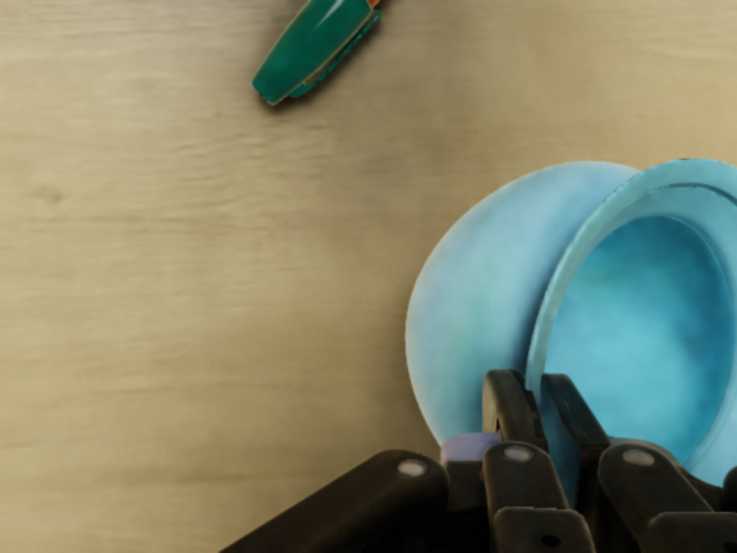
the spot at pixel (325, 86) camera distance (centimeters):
28.4
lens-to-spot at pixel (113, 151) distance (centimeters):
27.9
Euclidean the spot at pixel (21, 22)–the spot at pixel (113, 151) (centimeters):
5.6
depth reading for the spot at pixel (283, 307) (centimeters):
30.0
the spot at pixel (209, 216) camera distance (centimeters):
28.9
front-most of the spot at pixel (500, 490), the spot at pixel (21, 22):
spot at pixel (500, 490)
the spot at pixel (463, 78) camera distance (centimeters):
29.0
